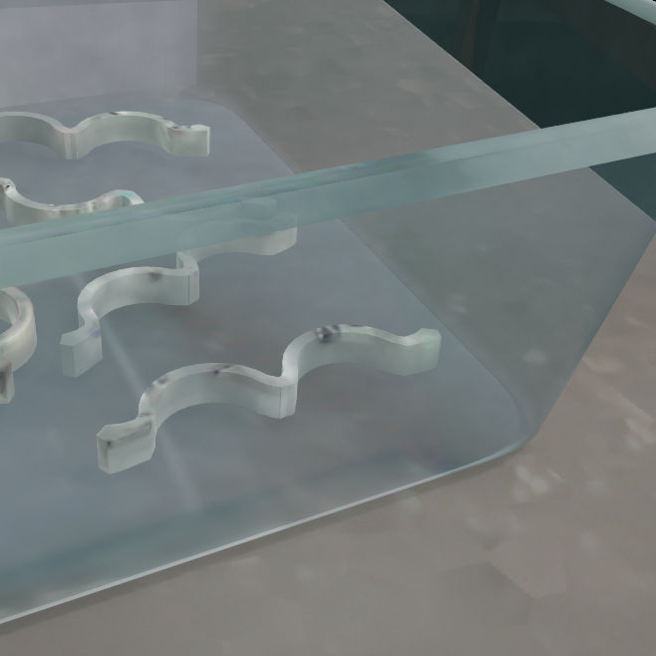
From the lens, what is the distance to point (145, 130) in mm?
319

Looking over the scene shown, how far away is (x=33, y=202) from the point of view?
10.59 inches

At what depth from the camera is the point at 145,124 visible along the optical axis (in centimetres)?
31.8

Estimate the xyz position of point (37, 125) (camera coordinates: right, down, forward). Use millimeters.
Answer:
(-82, -57, 312)

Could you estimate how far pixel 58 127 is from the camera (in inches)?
12.09

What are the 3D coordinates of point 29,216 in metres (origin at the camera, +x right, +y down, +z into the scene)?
(-0.073, -0.027, 0.269)

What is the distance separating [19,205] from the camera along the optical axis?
10.58 inches

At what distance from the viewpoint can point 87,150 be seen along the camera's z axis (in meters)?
0.311

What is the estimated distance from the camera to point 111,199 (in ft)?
0.899

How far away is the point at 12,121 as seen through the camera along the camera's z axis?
312 mm

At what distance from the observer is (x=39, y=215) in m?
0.268

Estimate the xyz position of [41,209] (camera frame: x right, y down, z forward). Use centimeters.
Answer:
(-7.0, -2.9, 26.7)
